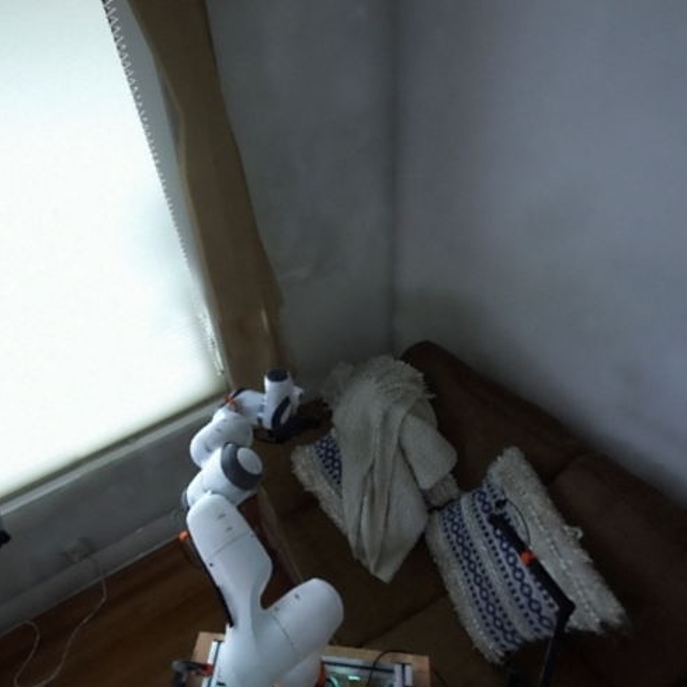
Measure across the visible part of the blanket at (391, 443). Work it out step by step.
Physical size ~ 69.1 cm
Edge pixels: (375, 357), (412, 547)
Size in the image = sqrt((412 - 375)**2 + (547 - 357)**2) = 194 px
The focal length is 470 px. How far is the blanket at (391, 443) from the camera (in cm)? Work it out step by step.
Distance = focal length * physical size / size in the image = 470 * 69.1 / 194 = 167.4 cm
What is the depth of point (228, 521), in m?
0.91
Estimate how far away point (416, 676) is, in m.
1.14
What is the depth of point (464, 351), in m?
1.94
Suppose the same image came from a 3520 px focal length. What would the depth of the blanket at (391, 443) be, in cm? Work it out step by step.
Distance = focal length * physical size / size in the image = 3520 * 69.1 / 194 = 1253.8 cm
